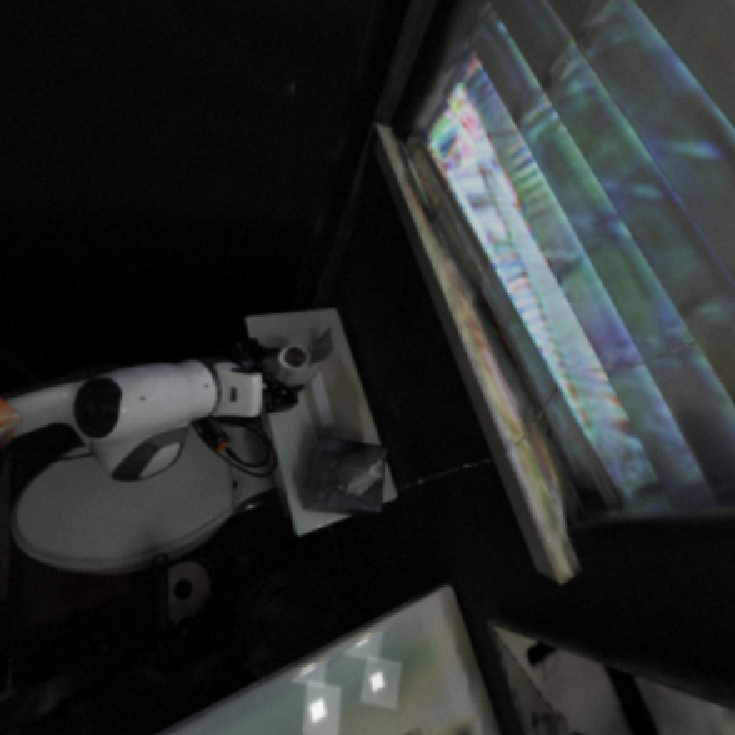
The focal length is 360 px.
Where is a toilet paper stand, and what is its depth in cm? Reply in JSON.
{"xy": [162, 625], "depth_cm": 65.8}
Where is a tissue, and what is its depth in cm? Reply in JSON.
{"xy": [362, 470], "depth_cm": 52.9}
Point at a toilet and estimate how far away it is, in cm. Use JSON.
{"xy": [130, 560], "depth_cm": 85.2}
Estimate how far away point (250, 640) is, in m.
1.006
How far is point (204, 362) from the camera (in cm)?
51.5
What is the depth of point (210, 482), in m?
0.953
